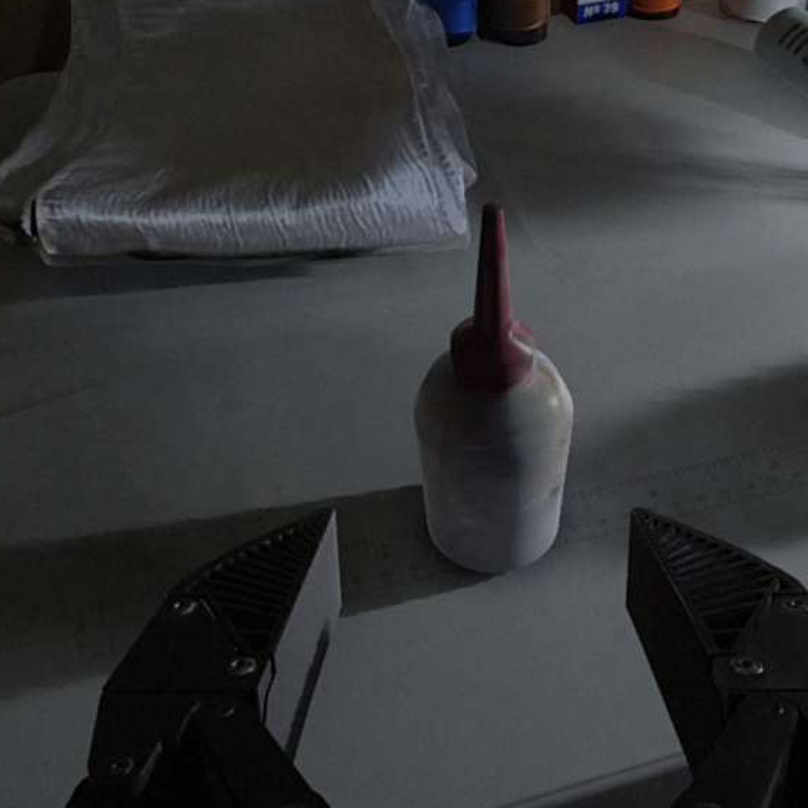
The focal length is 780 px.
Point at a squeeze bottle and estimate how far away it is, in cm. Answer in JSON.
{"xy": [484, 497], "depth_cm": 23.1}
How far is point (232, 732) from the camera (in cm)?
11.0
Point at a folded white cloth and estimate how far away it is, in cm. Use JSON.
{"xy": [169, 73], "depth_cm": 42.7}
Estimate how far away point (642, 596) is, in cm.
17.5
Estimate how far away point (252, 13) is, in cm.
46.9
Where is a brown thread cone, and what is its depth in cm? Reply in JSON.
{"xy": [500, 13], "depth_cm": 53.6}
